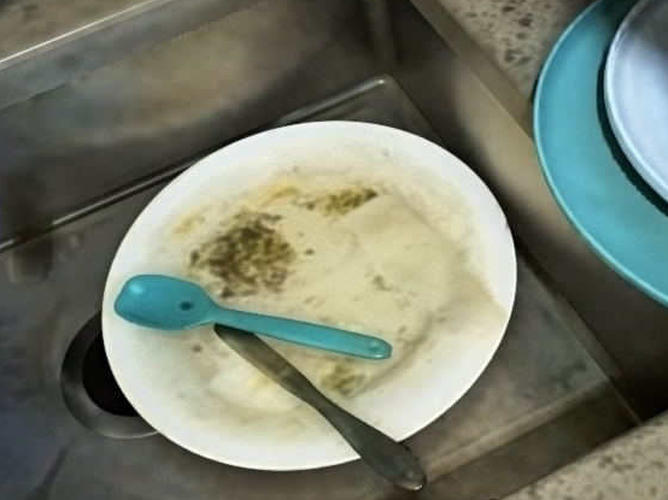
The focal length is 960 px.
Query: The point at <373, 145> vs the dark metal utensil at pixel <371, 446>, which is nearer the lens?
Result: the dark metal utensil at pixel <371, 446>
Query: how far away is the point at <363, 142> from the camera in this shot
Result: 69.3 cm
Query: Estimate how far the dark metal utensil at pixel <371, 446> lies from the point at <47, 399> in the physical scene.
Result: 23.0 cm
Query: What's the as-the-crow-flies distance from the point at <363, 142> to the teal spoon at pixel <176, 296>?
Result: 17.5 cm
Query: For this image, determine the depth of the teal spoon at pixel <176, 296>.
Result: 64.0 cm
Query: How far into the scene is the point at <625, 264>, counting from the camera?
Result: 41.7 cm
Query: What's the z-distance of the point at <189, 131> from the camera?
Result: 72.0 cm
